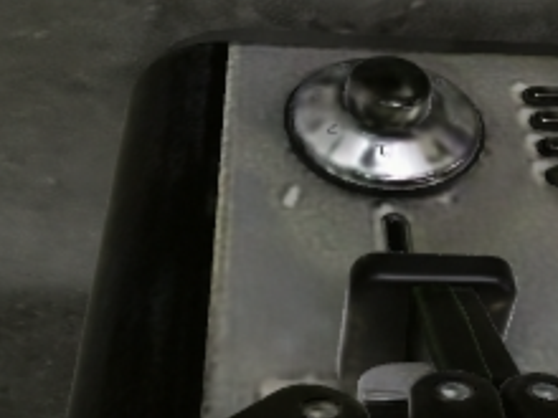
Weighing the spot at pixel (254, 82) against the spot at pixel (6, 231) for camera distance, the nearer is the spot at pixel (254, 82).
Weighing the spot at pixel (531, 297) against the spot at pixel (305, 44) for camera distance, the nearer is the spot at pixel (531, 297).
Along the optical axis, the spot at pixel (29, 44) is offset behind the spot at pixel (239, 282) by 7.7cm.
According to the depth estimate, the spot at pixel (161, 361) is 18.9cm from the camera.
